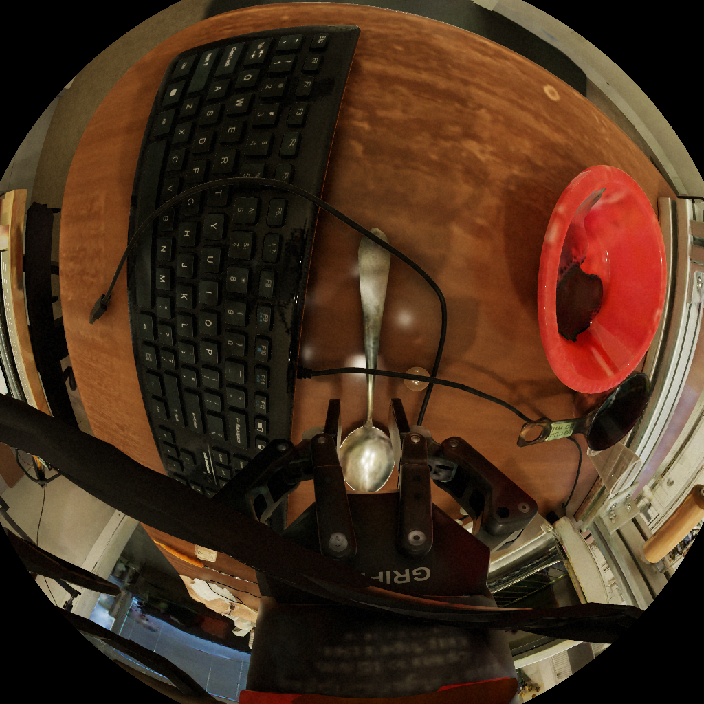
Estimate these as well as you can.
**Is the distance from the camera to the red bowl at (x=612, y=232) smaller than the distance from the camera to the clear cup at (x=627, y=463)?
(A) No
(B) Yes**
B

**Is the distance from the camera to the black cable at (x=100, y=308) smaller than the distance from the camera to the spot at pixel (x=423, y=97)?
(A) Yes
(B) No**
B

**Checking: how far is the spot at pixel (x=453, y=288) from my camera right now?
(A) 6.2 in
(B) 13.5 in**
A

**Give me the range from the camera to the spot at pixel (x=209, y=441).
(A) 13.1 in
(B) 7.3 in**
B

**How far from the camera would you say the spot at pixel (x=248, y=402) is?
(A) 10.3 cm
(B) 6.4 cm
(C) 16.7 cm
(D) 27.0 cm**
C

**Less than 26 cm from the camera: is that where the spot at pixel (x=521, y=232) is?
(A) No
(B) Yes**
B

